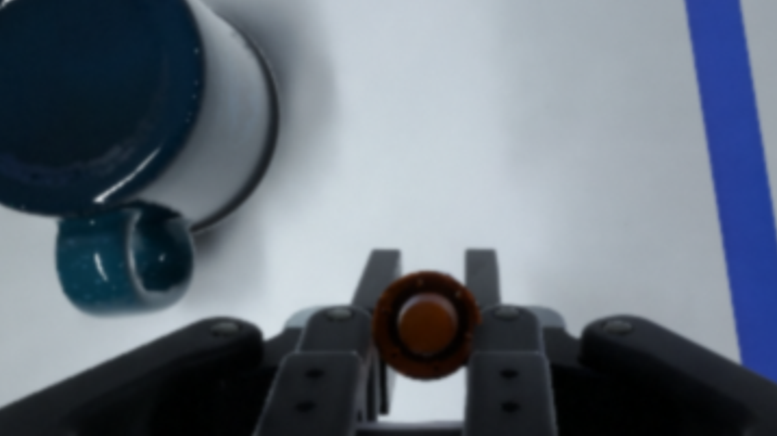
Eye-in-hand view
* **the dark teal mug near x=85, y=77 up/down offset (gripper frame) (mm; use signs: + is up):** +36
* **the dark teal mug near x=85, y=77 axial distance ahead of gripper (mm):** 98
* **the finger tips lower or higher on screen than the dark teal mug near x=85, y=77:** lower
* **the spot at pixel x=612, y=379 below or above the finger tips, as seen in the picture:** below
